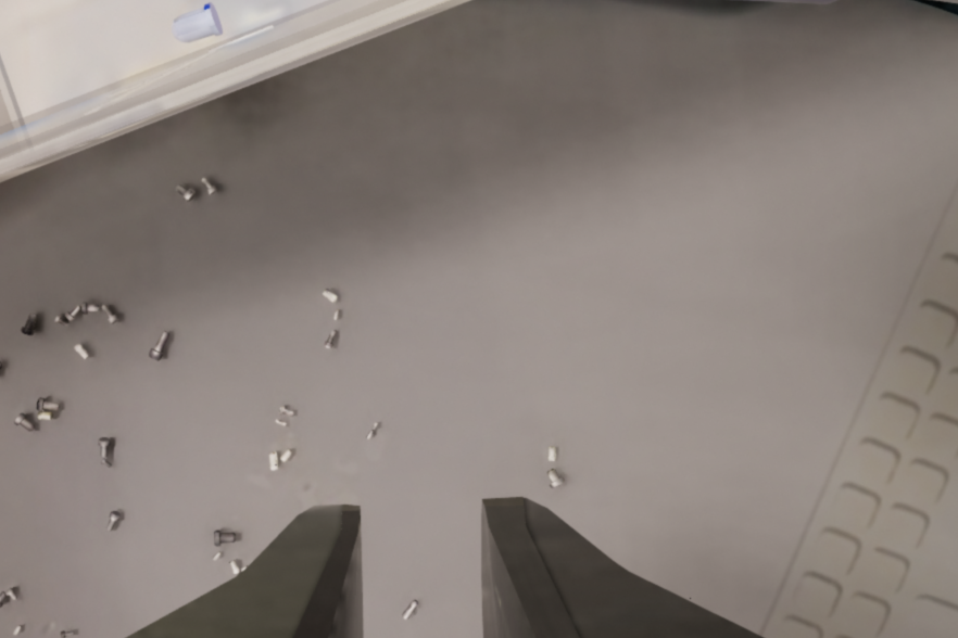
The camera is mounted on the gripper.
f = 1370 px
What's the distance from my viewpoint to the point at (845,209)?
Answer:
25.0 centimeters
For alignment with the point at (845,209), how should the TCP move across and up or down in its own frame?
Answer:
7.9 centimeters to the right and 3.9 centimeters up
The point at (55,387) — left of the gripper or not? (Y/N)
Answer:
Y
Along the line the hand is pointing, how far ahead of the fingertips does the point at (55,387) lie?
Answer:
13.7 centimeters
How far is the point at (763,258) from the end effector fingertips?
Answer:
13.9 centimeters
